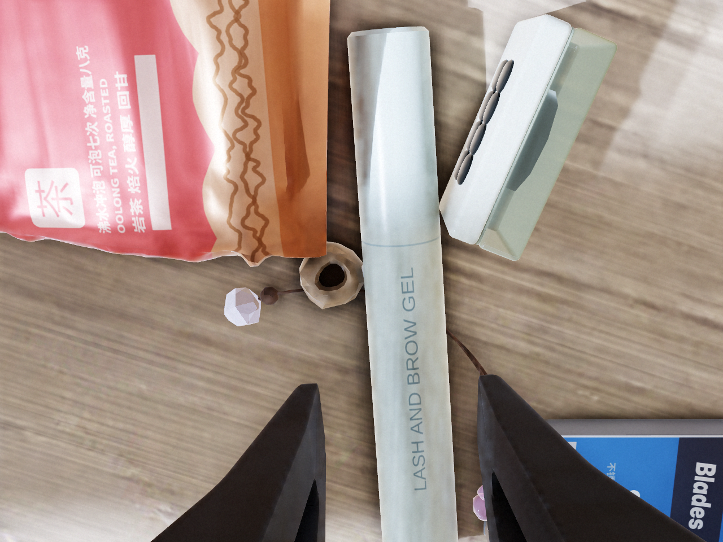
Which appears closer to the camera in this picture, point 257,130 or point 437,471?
point 257,130

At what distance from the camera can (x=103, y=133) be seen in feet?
0.380

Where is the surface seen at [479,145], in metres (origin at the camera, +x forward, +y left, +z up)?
(0.124, -0.020, 0.021)

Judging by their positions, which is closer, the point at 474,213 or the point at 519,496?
the point at 519,496

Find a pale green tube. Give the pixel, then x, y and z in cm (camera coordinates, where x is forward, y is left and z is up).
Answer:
(378,115), at (12.7, -0.3, 2.7)

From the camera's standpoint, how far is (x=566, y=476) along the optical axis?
3.06 inches

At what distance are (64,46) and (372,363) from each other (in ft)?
0.254

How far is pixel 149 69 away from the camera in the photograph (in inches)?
4.43

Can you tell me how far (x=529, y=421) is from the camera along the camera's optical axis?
3.65 inches

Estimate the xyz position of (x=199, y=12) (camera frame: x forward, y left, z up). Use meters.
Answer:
(0.109, 0.024, 0.038)

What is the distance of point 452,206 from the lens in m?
0.128

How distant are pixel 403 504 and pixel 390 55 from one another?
0.086m

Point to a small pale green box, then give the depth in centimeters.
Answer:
(516,179), 11.9 centimeters

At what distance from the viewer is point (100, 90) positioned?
0.114m

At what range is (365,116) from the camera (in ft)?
0.422

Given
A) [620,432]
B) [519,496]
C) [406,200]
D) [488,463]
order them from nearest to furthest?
[519,496] → [488,463] → [406,200] → [620,432]

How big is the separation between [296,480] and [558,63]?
0.241 feet

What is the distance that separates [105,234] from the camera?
0.395 ft

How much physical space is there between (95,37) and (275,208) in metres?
0.038
